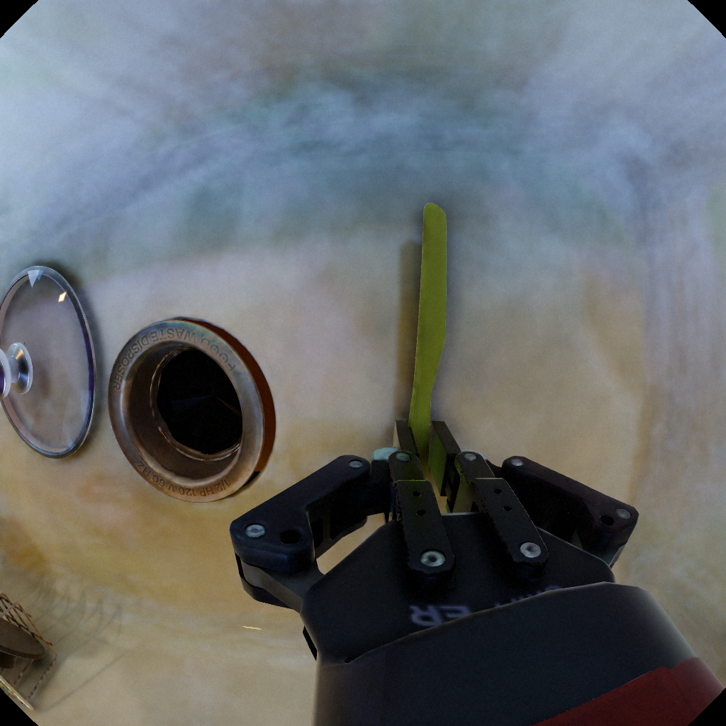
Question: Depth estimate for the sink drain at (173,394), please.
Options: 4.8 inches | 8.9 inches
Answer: 8.9 inches

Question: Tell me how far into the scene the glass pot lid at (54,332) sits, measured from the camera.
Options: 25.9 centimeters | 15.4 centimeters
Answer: 15.4 centimeters

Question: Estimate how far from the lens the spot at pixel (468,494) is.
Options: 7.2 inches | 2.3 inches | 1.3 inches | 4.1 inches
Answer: 4.1 inches

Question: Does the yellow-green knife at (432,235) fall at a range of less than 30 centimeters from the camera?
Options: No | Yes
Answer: Yes

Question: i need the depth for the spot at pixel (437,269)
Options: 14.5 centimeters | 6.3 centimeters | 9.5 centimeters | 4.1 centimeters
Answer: 14.5 centimeters

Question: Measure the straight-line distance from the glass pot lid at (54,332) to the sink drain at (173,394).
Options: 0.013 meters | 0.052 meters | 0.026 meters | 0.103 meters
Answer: 0.103 meters

